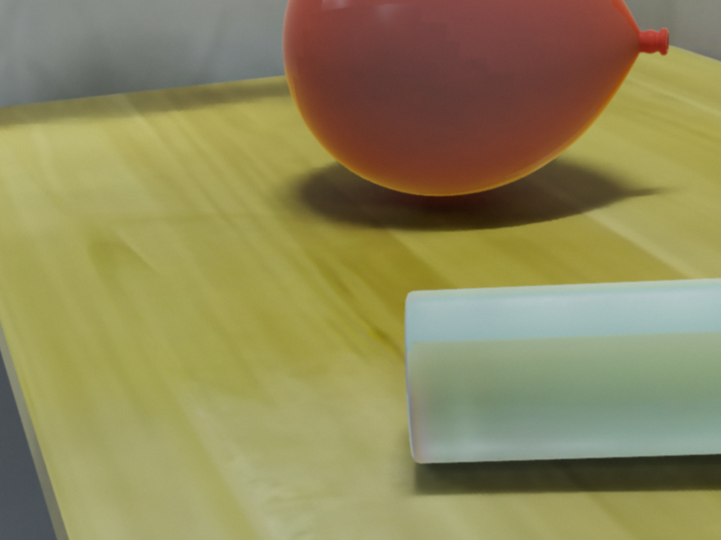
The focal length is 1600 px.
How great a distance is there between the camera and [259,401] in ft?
1.625

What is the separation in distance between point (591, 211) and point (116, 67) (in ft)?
1.306

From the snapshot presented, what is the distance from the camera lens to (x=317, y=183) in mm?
736

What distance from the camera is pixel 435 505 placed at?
0.423 m

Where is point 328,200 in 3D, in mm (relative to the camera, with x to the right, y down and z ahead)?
(-14, -31, 707)

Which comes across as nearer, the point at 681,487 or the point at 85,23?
the point at 681,487

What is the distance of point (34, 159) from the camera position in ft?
2.649

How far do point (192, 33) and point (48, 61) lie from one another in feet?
0.291

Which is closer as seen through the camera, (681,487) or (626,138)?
(681,487)

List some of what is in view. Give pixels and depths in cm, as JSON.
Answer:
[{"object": "inflated red balloon", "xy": [359, 45], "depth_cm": 63.5}]

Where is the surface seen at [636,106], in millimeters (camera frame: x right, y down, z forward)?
(146, -86, 847)

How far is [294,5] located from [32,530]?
53.0cm

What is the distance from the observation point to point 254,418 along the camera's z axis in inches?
19.03

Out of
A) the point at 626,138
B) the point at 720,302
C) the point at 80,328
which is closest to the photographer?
the point at 720,302

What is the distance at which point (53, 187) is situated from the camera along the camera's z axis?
2.472ft

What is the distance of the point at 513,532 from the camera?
40.7cm

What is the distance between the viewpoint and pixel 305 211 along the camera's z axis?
0.693 m

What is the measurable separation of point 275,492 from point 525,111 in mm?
256
